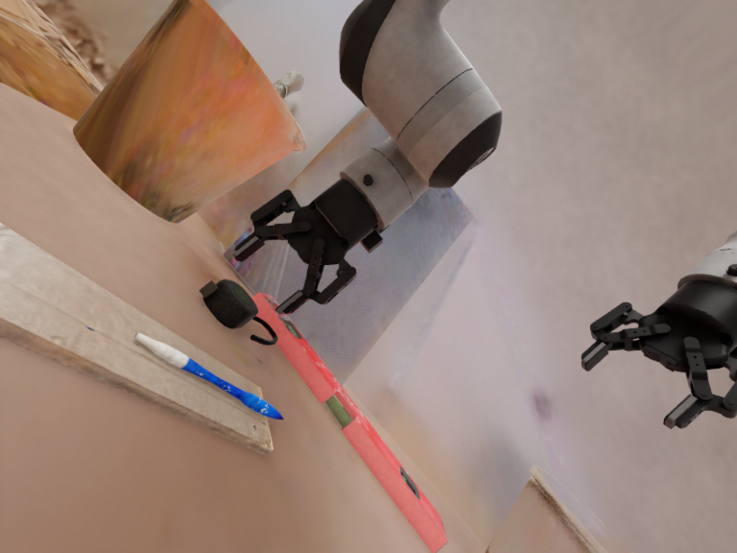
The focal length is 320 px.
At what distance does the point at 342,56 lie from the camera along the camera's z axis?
0.970ft

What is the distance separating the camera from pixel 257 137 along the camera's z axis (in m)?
0.420

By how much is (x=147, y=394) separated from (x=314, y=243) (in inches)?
8.86

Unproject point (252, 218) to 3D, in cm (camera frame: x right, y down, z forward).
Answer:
(-14.1, -7.1, 39.2)

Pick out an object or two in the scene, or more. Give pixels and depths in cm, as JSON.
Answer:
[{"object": "black tape measure", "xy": [229, 304], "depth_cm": 36.2}, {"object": "red spirit level", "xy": [305, 353], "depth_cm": 47.8}, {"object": "orange bucket", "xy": [162, 105], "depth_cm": 36.8}]

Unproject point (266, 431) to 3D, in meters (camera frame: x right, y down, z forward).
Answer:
(-0.087, 0.132, 0.274)

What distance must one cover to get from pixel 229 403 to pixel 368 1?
0.351 meters

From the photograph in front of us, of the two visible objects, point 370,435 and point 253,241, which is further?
point 370,435

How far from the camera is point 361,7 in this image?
27.6 centimetres

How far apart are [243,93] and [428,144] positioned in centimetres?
24.0

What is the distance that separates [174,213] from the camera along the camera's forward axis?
447 mm

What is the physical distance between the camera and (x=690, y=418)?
32.7 cm

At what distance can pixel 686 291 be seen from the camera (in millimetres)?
381

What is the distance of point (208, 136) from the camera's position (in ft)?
1.288

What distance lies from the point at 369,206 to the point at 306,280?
0.374 ft

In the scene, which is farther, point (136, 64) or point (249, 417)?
point (136, 64)

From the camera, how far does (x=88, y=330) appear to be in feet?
0.616
